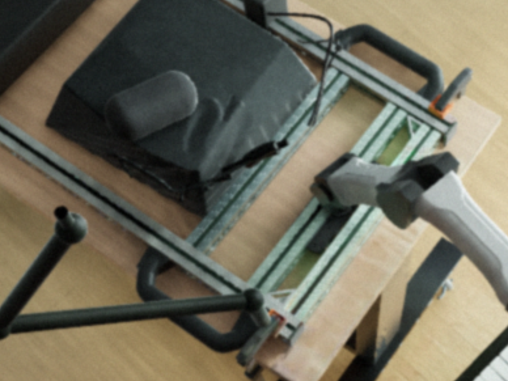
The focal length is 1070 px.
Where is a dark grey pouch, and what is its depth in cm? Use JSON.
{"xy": [165, 100], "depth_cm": 162.5}
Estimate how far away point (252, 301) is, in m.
1.57
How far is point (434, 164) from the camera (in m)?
1.41
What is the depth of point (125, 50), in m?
1.75
